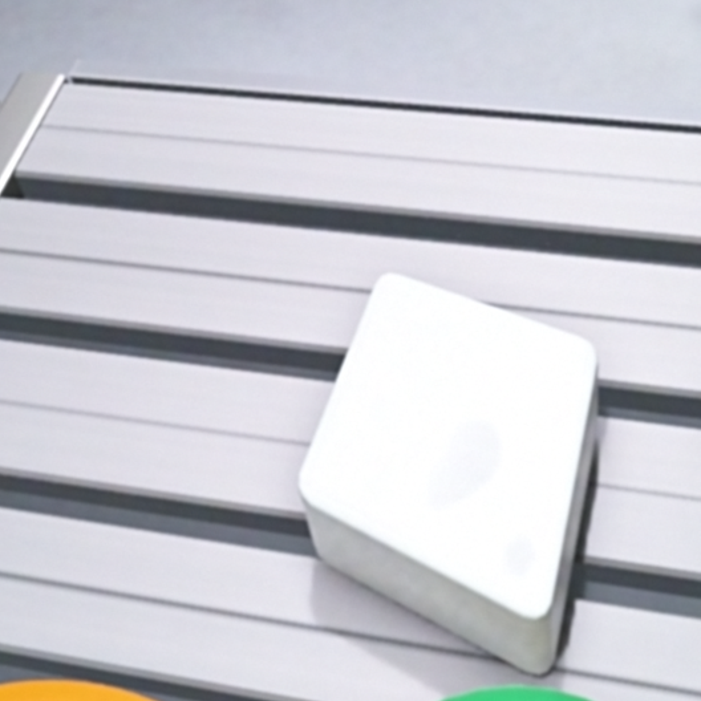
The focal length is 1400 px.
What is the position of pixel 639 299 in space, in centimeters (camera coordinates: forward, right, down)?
(30.9, 6.4, -1.1)

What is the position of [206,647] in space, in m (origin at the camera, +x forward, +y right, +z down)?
(0.268, -0.027, 0.057)

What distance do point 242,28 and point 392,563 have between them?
142.7cm

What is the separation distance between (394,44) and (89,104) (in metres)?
1.227

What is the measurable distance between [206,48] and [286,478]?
136.9cm

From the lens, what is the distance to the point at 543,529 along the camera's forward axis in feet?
0.806

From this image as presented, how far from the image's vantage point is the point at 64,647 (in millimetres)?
272

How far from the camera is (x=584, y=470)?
0.269m

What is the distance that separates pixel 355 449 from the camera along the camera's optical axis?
10.30 inches

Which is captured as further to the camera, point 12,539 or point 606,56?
point 606,56

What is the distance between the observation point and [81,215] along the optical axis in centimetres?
34.7

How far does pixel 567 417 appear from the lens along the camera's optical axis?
0.260 m

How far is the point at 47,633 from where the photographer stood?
0.274 metres

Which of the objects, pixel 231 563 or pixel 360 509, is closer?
pixel 360 509

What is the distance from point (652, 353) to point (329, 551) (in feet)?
0.275

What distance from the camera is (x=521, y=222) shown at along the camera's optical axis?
0.328 meters

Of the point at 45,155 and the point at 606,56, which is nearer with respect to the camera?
the point at 45,155
